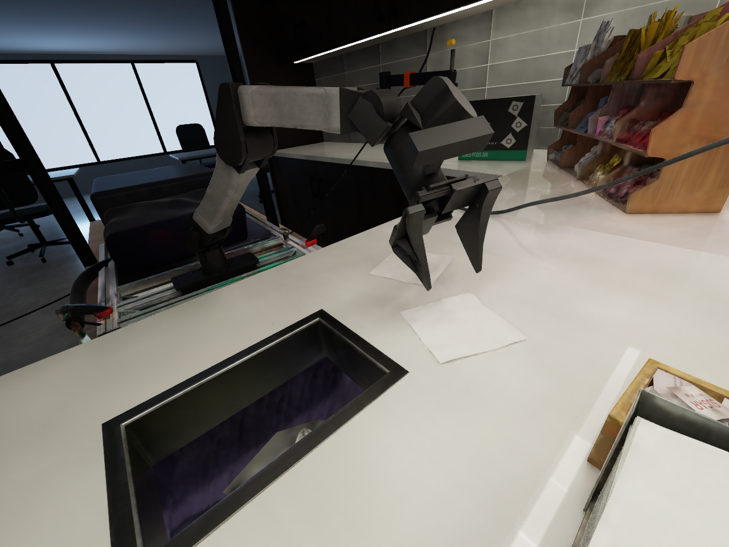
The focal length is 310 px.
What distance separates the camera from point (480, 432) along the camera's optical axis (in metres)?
0.290

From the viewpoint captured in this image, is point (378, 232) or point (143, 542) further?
point (378, 232)

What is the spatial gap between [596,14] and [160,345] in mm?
1860

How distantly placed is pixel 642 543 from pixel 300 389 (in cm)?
55.0

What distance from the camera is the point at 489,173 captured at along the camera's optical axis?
1.207 metres

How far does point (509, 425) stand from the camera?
294 mm

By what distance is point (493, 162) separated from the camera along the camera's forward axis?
1.395 metres

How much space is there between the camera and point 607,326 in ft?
1.313

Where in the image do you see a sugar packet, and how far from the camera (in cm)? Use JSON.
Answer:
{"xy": [711, 407], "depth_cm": 22.4}

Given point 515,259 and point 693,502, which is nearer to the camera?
point 693,502

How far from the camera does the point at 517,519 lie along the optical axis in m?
0.229

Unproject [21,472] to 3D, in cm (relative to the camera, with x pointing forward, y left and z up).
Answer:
(29.6, 33.0, -19.1)

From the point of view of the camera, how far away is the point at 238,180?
569 mm

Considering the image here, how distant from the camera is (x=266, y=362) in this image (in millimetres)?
429

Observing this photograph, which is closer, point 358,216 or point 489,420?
point 489,420

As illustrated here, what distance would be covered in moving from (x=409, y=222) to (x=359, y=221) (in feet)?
5.614

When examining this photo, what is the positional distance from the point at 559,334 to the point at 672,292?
0.709ft

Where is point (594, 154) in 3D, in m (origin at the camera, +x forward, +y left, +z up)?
(0.960, -0.718, 0.371)
